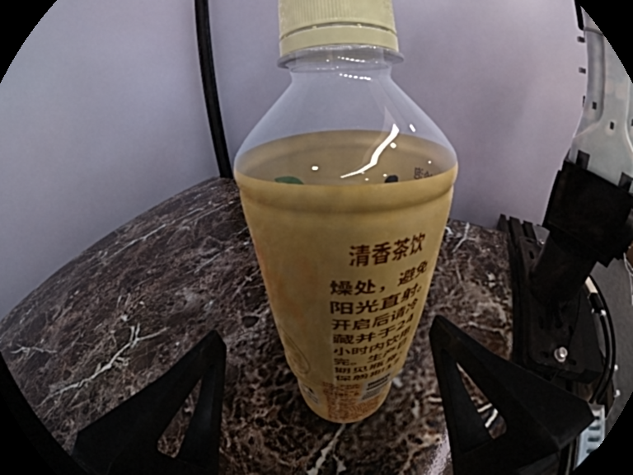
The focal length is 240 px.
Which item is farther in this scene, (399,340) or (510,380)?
(399,340)

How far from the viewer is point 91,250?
14.17 inches

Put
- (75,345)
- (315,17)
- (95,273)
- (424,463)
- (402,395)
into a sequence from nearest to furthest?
(315,17) < (424,463) < (402,395) < (75,345) < (95,273)

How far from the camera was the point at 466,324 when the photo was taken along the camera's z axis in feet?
0.618

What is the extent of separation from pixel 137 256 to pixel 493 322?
1.626ft

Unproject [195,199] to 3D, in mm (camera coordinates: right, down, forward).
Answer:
(-277, -88, 505)

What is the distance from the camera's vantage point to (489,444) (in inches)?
1.64

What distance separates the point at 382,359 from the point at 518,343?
0.641 ft

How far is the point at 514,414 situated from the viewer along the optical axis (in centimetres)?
3.6

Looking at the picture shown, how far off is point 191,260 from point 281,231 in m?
0.312

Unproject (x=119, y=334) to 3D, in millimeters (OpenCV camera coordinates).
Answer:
(-225, 111, 198)

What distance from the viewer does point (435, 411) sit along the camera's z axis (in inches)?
5.09

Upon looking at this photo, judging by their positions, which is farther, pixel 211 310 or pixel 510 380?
pixel 211 310

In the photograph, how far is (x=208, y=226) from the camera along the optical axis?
1.275 ft

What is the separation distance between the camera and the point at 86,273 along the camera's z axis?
29.4cm

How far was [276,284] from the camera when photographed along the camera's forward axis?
2.52 inches

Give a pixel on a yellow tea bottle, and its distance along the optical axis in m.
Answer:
(350, 210), 0.042 m

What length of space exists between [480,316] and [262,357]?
20.9cm
